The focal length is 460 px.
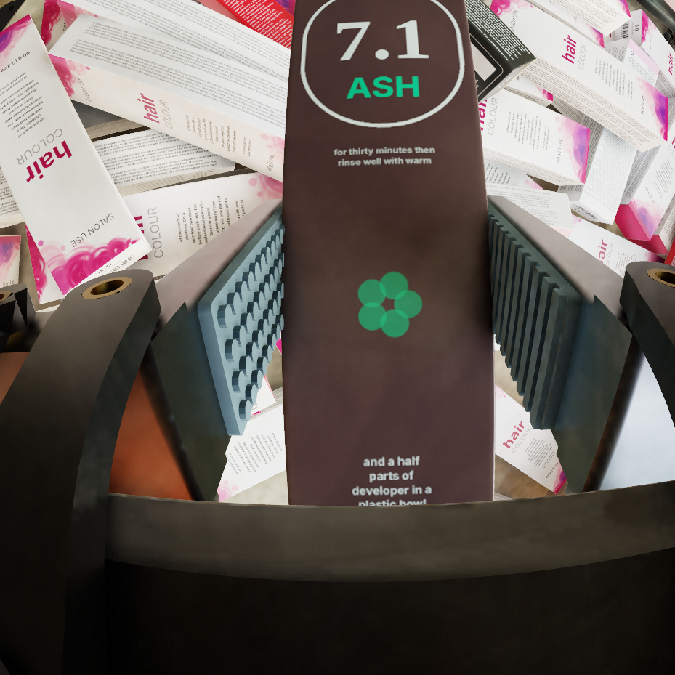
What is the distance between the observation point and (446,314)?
0.090m

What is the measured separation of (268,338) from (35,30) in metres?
0.245

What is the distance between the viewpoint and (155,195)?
219 mm

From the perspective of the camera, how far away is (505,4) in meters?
0.231

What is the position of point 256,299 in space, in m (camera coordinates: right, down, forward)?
(-0.014, -0.006, 0.075)

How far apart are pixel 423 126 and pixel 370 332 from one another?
1.85 inches

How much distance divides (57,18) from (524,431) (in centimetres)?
46.4

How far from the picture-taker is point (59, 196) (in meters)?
0.181

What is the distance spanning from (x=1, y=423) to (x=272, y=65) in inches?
9.04

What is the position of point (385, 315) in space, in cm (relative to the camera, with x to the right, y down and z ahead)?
(1.0, -0.4, 9.2)

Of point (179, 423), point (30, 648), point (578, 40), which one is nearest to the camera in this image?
point (30, 648)

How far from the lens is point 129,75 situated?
0.176 m

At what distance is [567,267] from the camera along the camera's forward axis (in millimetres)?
58

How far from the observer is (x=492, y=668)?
15mm

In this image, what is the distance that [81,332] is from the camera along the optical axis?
3.7cm

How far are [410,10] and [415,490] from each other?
0.375ft

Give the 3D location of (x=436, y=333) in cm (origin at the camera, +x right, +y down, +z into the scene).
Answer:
(2.0, -0.1, 9.0)

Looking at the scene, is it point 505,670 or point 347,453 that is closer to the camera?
point 505,670

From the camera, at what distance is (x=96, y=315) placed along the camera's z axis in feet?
0.131

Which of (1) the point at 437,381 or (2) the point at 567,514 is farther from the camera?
(1) the point at 437,381

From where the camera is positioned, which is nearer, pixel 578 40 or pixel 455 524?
pixel 455 524

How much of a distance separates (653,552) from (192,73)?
22.9 cm

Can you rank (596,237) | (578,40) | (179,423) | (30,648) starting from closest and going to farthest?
1. (30,648)
2. (179,423)
3. (578,40)
4. (596,237)
